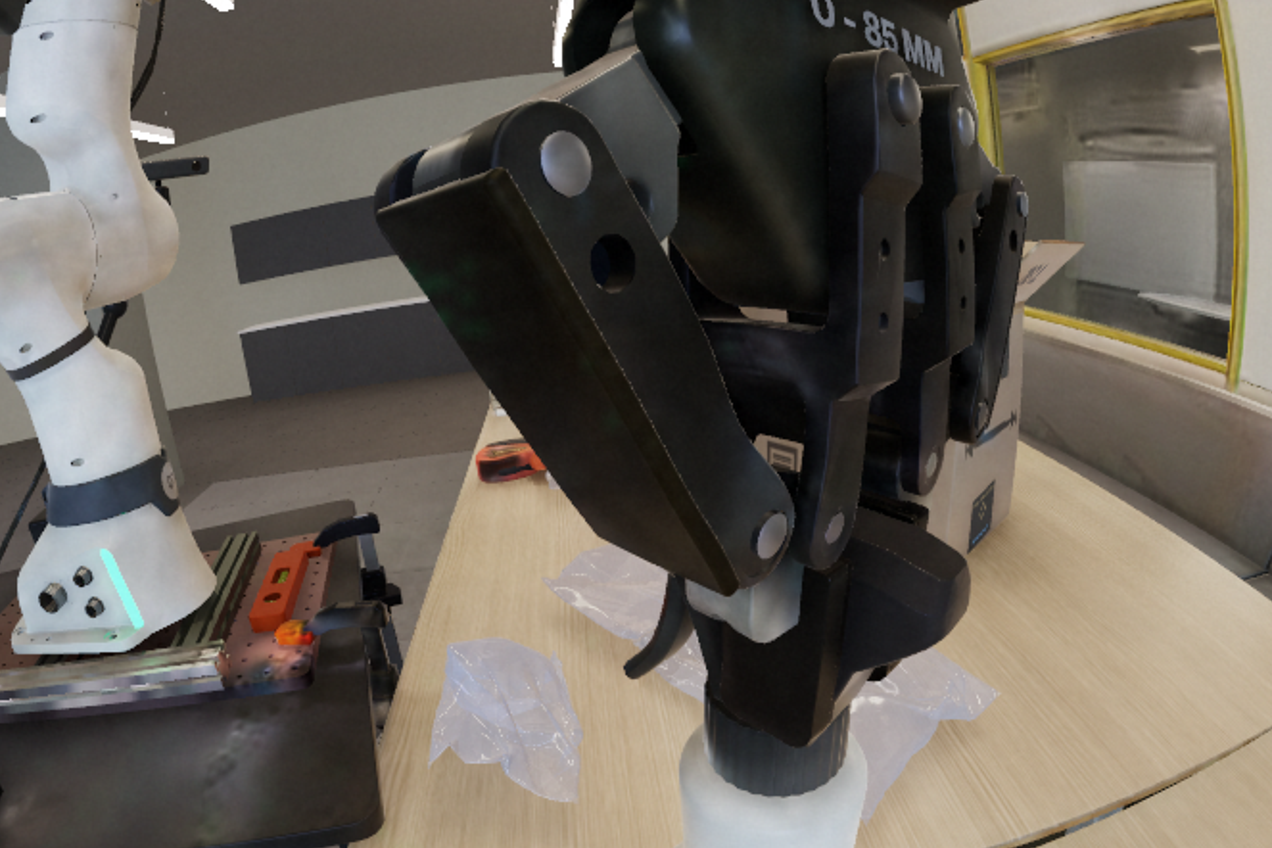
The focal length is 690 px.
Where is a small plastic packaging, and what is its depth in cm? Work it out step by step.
Pixel: (518, 712)
Endpoints: (439, 702), (581, 728)
Span in the image = √((581 − 439)² + (728 − 702)²) = 144 px
True span ≈ 9.5 cm
Distance = focal length × true span / span in the image = 690 × 9.5 / 144 = 45.5 cm
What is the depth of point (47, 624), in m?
0.512
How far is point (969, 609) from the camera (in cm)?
55.0
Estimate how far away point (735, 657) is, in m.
0.115
